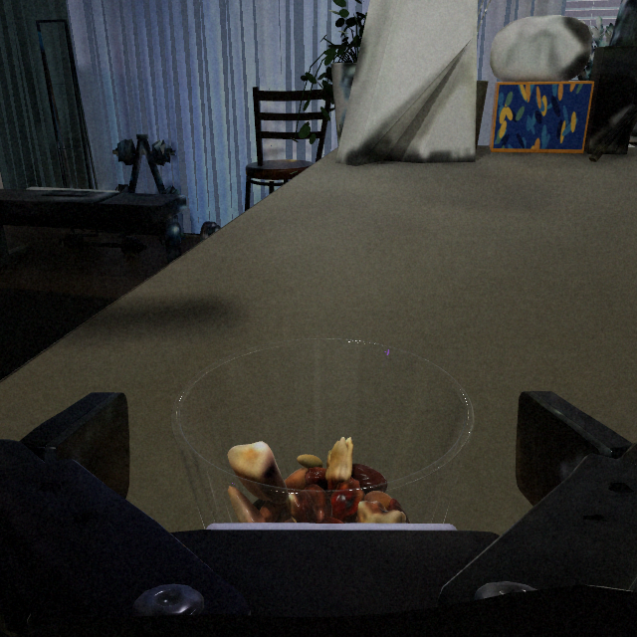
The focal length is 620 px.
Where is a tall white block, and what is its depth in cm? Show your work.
Pixel: (426, 42)
Edges: (352, 82), (476, 83)
Span in the image = √((476 - 352)² + (83 - 82)²) = 124 px
True span ≈ 19.2 cm
Depth = focal length × true span / span in the image = 620 × 19.2 / 124 = 96.0 cm
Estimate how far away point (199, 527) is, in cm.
23.2
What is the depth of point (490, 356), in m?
0.359
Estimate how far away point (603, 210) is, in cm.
69.1
